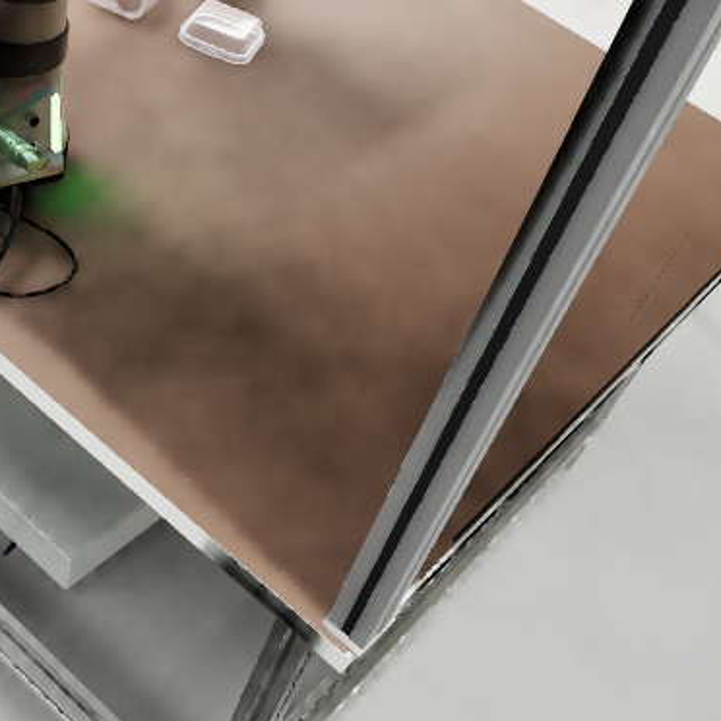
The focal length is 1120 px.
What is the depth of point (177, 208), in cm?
127.3
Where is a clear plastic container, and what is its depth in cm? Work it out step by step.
Position in the image: (231, 37)
Edge pixels: (188, 18), (259, 46)
Span in the image = √((259 - 188)² + (46 - 18)²) = 76 px
True span ≈ 10.3 cm
Distance from the camera = focal length × true span / span in the image = 1120 × 10.3 / 76 = 151.8 cm
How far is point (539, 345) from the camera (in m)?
0.710
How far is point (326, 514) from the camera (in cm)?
102.4
